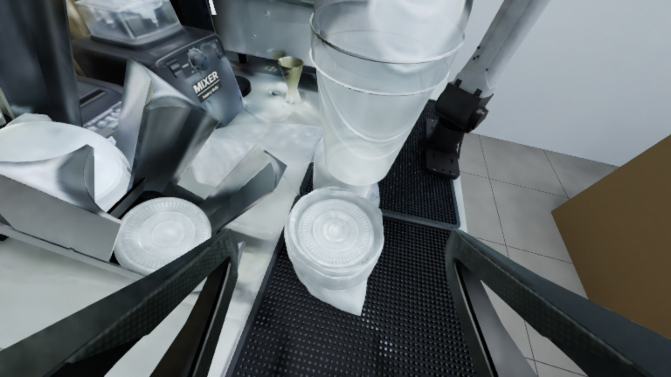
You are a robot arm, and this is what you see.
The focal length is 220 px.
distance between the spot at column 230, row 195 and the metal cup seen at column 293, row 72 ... 389 mm
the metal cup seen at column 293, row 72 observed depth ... 539 mm
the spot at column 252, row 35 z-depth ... 610 mm
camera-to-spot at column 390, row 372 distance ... 268 mm
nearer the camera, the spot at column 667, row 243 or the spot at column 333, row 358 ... the spot at column 333, row 358
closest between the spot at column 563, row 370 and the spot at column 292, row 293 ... the spot at column 292, row 293
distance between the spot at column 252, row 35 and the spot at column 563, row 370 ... 1853 mm
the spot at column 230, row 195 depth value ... 277 mm
